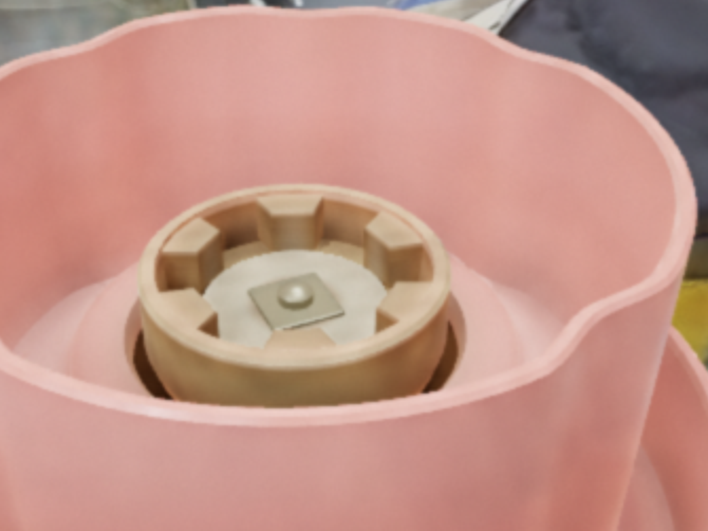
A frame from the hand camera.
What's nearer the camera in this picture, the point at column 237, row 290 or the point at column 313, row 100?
The point at column 237, row 290

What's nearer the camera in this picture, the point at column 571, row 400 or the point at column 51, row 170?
The point at column 571, row 400

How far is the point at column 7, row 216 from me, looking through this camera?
Roughly 14.1cm

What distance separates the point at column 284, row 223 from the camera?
Roughly 13.7cm

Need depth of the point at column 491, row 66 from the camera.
Roughly 14.5cm

